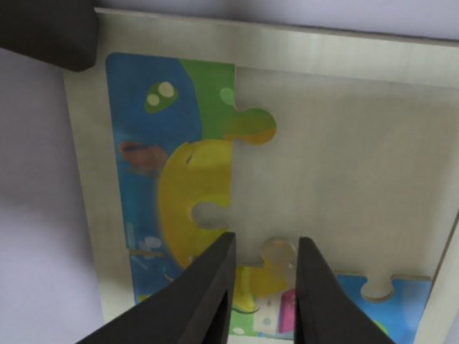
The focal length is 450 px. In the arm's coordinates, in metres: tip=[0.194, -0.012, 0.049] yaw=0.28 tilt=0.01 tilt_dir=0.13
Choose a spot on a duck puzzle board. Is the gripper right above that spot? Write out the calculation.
Duck puzzle board: pixel (449, 143)
Going straight down, the gripper lands at: (268, 232)
Gap right in the picture ≈ 0.043 m
Gap up in the picture ≈ 0.030 m
Picture right, in the arm's axes = (cos(yaw), sin(yaw)) = (cos(0.28), sin(0.28)) = (0.961, 0.276)
Picture up, in the arm's axes = (-sin(yaw), cos(yaw)) = (-0.276, 0.961)
Move = gap right × picture right + gap up × picture up = 0.043 × (0.961, 0.276) + 0.030 × (-0.276, 0.961) = (0.033, 0.041) m
New position = tip + move = (0.194, -0.012) + (0.033, 0.041) = (0.227, 0.029) m
Length of the move = √(0.033² + 0.041²) = 0.053 m
Lined up (within 0.02 m)? 0.053 ≥ 0.02, so no
